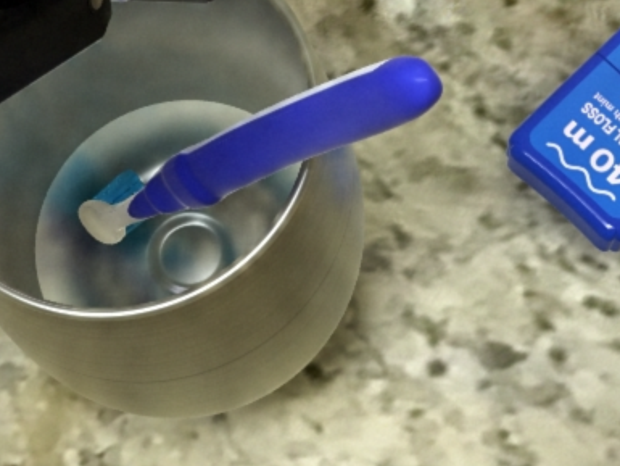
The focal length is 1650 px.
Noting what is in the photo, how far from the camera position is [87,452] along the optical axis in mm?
417

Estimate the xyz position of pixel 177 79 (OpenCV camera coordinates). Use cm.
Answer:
(-3.1, -3.6, 39.2)

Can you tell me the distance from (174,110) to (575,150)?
10.1 cm

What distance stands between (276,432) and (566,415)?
0.238 ft

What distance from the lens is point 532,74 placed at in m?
0.440

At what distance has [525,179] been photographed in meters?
0.426

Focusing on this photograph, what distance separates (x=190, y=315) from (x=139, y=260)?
0.328 feet

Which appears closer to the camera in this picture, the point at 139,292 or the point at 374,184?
the point at 139,292

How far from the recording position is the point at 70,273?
0.396m

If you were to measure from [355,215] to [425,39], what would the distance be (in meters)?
0.111

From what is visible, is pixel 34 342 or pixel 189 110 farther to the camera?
pixel 189 110

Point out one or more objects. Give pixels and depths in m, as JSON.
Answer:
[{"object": "toothbrush", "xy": [126, 202], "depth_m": 0.355}]

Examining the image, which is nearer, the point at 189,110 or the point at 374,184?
the point at 189,110

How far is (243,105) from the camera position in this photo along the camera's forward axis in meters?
0.395

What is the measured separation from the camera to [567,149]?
41.6 centimetres

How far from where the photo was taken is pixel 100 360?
0.320 metres

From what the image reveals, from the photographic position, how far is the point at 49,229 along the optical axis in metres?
0.395

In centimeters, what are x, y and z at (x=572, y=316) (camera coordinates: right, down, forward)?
(6.7, 2.1, 42.1)
